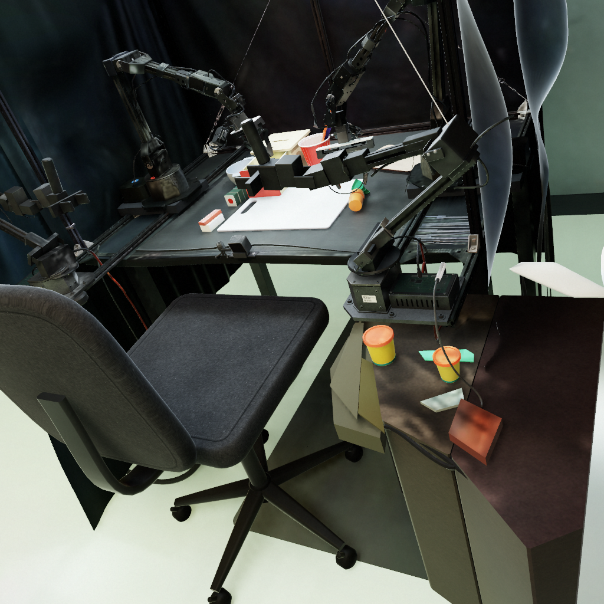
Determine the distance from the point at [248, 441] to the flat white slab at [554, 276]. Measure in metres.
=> approximately 0.72 m
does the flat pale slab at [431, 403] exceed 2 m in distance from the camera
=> no
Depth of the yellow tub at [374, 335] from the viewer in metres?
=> approximately 1.25 m
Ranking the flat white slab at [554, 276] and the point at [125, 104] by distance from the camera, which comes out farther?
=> the point at [125, 104]
